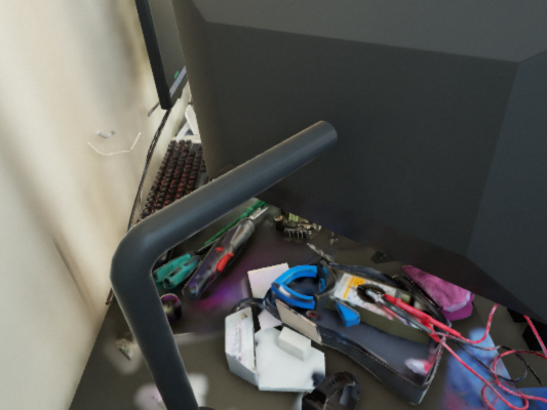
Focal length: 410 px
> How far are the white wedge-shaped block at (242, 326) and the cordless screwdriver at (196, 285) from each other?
12.2 cm
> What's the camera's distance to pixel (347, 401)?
54.5 cm
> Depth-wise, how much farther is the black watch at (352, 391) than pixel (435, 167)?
16.7 cm
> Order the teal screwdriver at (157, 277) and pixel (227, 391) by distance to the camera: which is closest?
pixel (227, 391)
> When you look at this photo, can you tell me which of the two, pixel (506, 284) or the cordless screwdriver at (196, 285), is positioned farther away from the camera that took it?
the cordless screwdriver at (196, 285)
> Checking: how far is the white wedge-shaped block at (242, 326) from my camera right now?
60.6 cm
